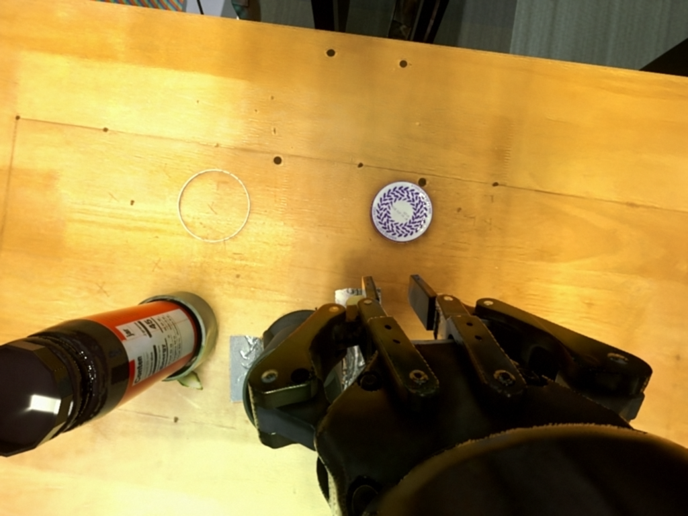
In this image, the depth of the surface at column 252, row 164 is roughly 10.1 in.
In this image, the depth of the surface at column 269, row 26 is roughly 10.2 in.
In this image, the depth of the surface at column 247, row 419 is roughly 9.9 in.
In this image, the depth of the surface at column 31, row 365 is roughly 5.2 in.
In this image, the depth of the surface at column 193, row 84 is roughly 10.2 in.
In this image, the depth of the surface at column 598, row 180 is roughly 9.8 in.
